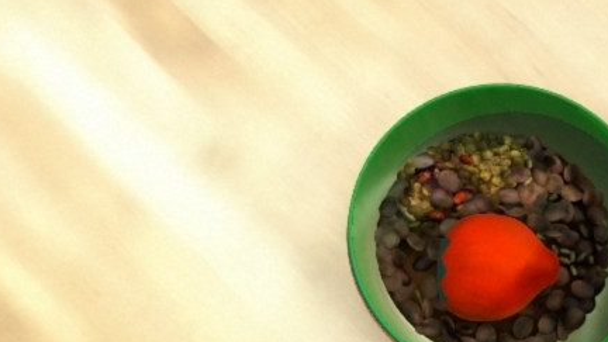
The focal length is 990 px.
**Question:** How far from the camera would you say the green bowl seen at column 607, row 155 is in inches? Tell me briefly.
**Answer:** 15.8 in from the camera.

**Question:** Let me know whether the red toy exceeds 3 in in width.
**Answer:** no

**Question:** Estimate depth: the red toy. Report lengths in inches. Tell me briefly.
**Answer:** About 15.2 in.

